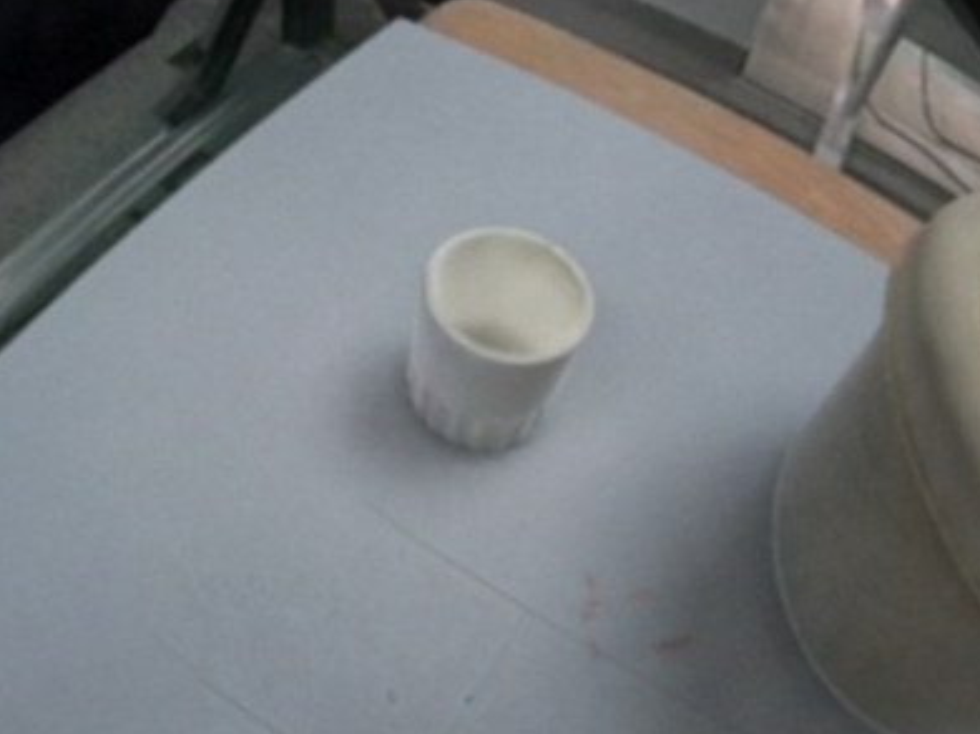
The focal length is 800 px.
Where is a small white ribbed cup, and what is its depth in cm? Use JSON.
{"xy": [506, 365], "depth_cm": 27.2}
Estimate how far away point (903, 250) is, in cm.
23.4
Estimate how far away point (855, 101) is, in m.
1.567
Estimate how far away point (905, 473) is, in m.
0.205
